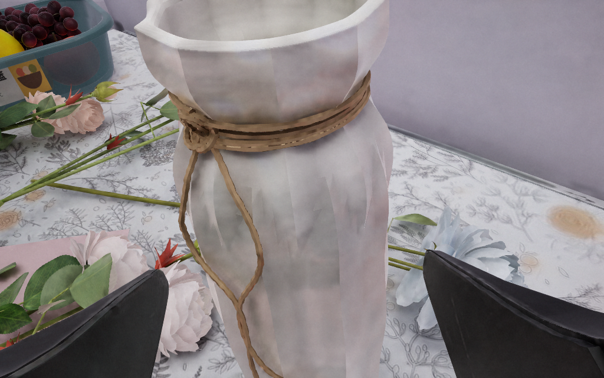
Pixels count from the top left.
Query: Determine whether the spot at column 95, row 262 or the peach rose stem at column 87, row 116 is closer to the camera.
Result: the spot at column 95, row 262
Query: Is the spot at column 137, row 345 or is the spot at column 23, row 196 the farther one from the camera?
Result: the spot at column 23, row 196
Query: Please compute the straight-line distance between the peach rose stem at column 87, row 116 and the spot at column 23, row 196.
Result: about 122 mm
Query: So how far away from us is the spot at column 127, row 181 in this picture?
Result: about 455 mm
